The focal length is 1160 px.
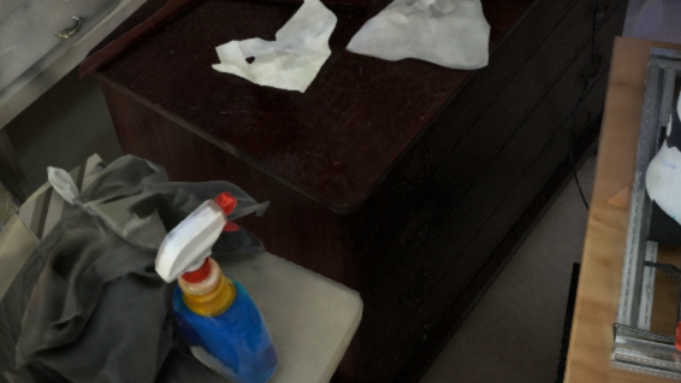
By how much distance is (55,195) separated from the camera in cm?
128.3

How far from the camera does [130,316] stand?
119.6 cm

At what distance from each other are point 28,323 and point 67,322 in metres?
0.041

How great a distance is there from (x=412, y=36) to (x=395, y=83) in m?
0.089

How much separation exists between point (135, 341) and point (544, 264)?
1.314m

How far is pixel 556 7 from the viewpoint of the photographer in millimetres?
1850

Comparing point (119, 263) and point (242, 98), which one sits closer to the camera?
point (119, 263)

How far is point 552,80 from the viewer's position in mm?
2013

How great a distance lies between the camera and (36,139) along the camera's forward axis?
8.274 feet

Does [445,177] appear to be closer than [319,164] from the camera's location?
No

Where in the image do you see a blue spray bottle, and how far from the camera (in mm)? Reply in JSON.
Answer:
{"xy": [235, 340], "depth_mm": 1171}

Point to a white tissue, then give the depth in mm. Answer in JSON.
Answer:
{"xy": [302, 39], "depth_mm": 1666}

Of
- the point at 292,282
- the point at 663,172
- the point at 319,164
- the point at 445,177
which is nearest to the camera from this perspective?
the point at 292,282

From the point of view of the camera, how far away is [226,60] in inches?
65.13

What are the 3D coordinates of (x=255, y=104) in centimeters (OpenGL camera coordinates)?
(-11.8, 12.1, -160.4)

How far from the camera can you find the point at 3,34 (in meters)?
1.983

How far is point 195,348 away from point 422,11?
676 mm

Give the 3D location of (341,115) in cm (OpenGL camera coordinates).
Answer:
(0.1, 10.5, -158.4)

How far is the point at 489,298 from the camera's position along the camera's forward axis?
231.4 cm

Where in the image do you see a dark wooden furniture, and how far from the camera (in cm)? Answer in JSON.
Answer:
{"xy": [511, 155], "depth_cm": 201.5}
